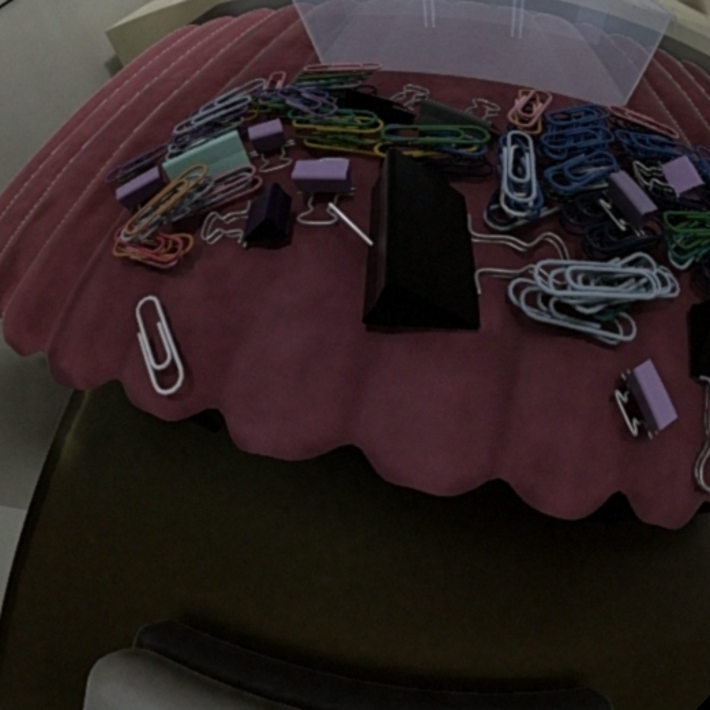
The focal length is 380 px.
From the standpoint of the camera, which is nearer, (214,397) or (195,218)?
(214,397)

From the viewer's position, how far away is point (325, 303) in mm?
83

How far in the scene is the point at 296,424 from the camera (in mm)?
74

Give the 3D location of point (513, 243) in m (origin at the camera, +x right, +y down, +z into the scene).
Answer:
(0.040, -0.027, 0.087)

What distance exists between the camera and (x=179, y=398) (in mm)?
79

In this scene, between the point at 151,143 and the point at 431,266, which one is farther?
the point at 151,143

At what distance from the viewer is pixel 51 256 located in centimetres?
10.3

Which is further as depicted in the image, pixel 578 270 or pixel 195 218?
pixel 195 218

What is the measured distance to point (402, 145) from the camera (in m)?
0.094

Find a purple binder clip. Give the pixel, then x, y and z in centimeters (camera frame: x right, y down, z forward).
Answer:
(327, 173), at (-0.6, -4.5, 8.7)

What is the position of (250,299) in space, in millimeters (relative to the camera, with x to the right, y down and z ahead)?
(-25, -14, 89)

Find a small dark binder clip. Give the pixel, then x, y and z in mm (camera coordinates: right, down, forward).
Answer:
(274, 211), at (-19, -34, 85)

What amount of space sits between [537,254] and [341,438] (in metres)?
0.064

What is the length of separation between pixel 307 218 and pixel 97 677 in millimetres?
356

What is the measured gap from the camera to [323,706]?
0.751 feet

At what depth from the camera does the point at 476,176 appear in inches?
3.64

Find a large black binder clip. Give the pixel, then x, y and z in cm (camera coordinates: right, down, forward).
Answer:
(438,260), at (1.7, -1.8, 7.3)

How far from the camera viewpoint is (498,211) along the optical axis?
9.0 cm
